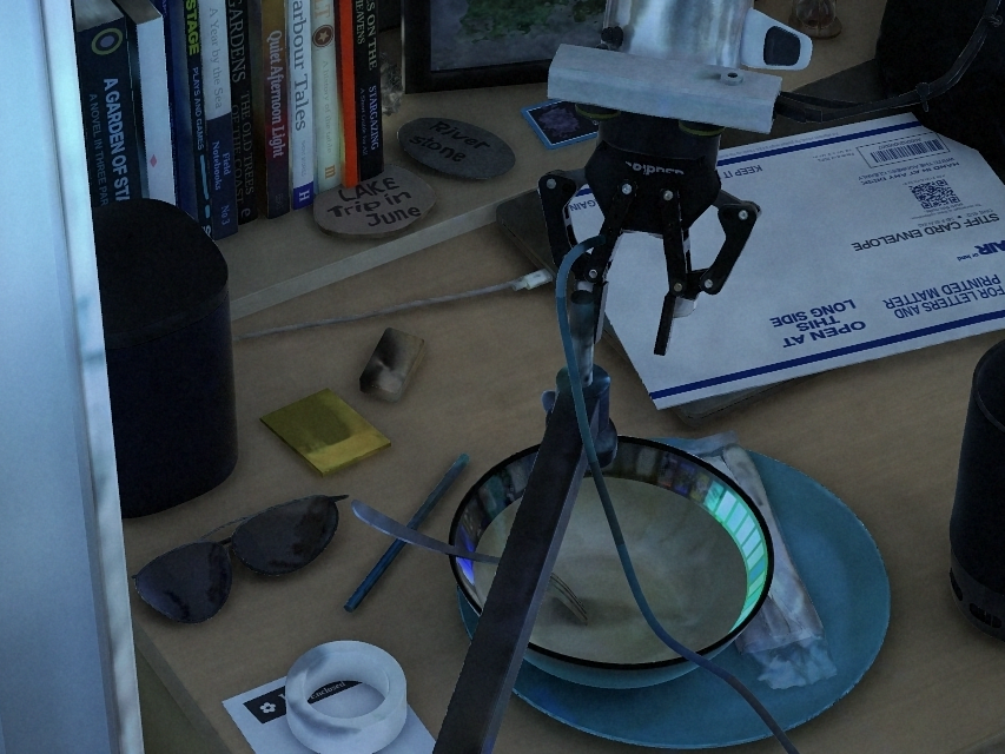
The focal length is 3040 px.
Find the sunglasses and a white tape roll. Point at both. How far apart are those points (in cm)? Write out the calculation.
Sunglasses: pixel (167, 586), depth ≈ 189.2 cm
White tape roll: pixel (305, 674), depth ≈ 182.7 cm
Gap across the image ≈ 10.1 cm
Depth gap = 189.2 − 182.7 = 6.5 cm
Straight-line distance = √(gap across the image² + depth gap²) = √(10.1² + 6.5²) = 12.0 cm
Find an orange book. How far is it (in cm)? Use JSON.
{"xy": [339, 26], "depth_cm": 208.7}
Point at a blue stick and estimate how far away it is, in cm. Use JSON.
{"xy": [448, 478], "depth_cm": 197.7}
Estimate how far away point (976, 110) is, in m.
2.192
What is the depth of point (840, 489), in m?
1.976
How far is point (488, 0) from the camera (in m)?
2.217
